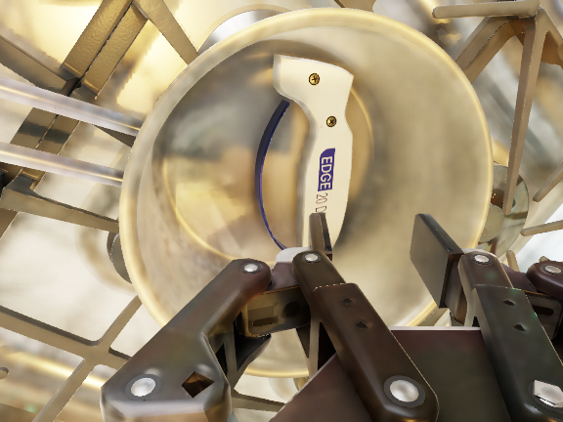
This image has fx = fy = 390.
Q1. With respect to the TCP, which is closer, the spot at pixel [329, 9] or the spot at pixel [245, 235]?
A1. Looks like the spot at pixel [329, 9].

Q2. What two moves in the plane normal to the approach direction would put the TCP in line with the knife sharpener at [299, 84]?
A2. The move is 2.8 centimetres to the left and 5.5 centimetres up.

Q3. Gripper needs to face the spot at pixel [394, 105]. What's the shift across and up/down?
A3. 3.0 centimetres to the right and 4.2 centimetres up to line up with the spot at pixel [394, 105].

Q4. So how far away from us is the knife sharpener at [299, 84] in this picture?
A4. Estimated at 23.0 centimetres.

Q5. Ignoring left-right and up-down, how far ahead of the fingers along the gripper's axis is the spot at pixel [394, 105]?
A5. Roughly 9.3 centimetres.

